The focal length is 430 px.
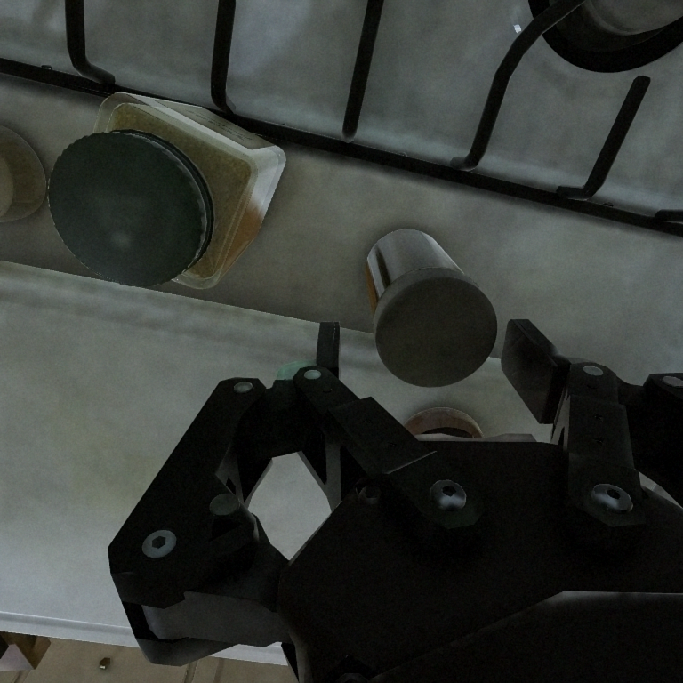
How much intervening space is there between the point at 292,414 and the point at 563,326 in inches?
8.06

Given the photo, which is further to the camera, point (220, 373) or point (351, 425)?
point (220, 373)

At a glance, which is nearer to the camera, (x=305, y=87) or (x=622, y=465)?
(x=622, y=465)

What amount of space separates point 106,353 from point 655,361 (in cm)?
31.8

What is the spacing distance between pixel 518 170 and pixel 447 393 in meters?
0.127

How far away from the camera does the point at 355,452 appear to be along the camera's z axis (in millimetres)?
91

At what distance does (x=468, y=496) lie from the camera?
0.075 metres

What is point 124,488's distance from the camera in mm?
257

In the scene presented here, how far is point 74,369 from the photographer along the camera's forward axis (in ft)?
0.729

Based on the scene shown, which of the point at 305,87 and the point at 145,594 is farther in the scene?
the point at 305,87

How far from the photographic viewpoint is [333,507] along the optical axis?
0.363 ft

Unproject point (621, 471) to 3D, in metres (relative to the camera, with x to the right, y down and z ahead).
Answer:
(0.051, 0.024, 0.079)

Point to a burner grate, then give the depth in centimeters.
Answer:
(667,220), 22.4 centimeters

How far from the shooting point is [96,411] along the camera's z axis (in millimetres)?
233

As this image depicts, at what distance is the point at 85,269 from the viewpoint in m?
0.242

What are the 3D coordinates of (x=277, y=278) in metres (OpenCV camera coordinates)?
(-0.036, -0.035, 0.244)

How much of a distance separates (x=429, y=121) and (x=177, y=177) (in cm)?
16.7

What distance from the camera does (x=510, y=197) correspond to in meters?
0.227
